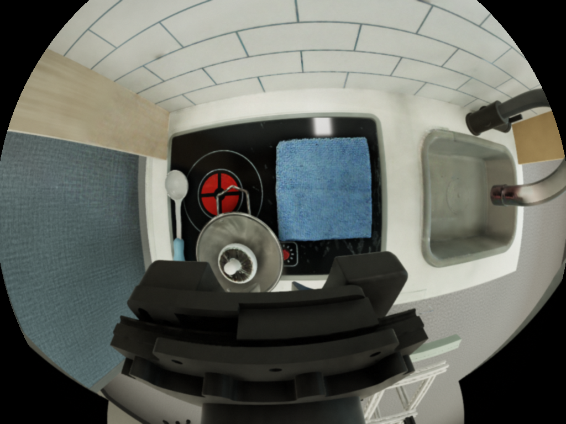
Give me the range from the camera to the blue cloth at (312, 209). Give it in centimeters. 20.7
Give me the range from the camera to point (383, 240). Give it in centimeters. 20.6
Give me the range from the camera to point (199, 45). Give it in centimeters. 11.6
